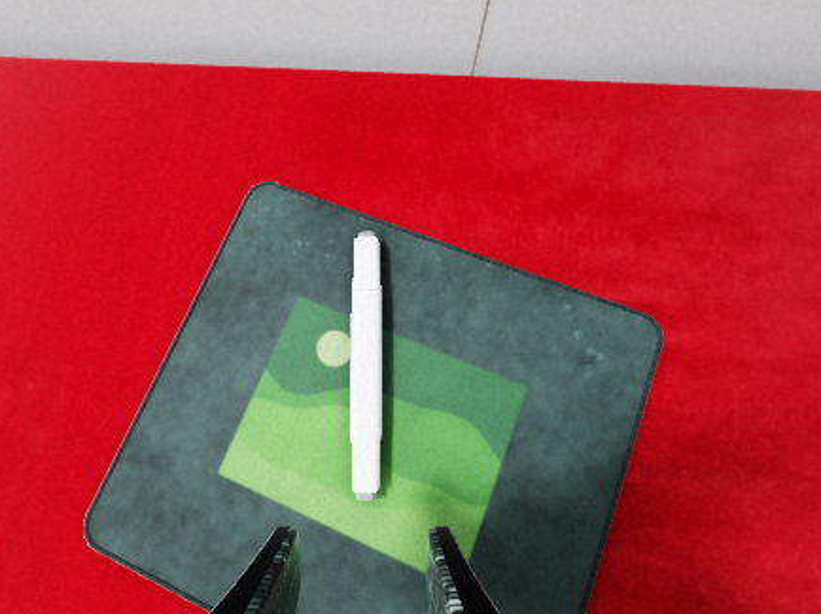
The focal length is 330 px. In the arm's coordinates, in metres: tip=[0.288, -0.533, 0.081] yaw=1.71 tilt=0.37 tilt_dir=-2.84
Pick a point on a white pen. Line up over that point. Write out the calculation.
White pen: pixel (364, 329)
Spot straight below the gripper: (382, 472)
Offset right in the picture ≈ -0.010 m
Offset up in the picture ≈ 0.080 m
Picture right, in the arm's axes = (cos(yaw), sin(yaw)) = (cos(1.71), sin(1.71)) = (-0.139, 0.990)
Picture up, in the arm's axes = (-sin(yaw), cos(yaw)) = (-0.990, -0.139)
Move = offset right × picture right + offset up × picture up = -0.010 × (-0.139, 0.990) + 0.080 × (-0.990, -0.139) = (-0.078, -0.021) m
Goal = tip + move = (0.288, -0.533) + (-0.078, -0.021) = (0.210, -0.554) m
Distance to move = √((-0.078)² + (-0.021)²) = 0.081 m
Lined up already (within 0.02 m)? 0.081 ≥ 0.02, so no
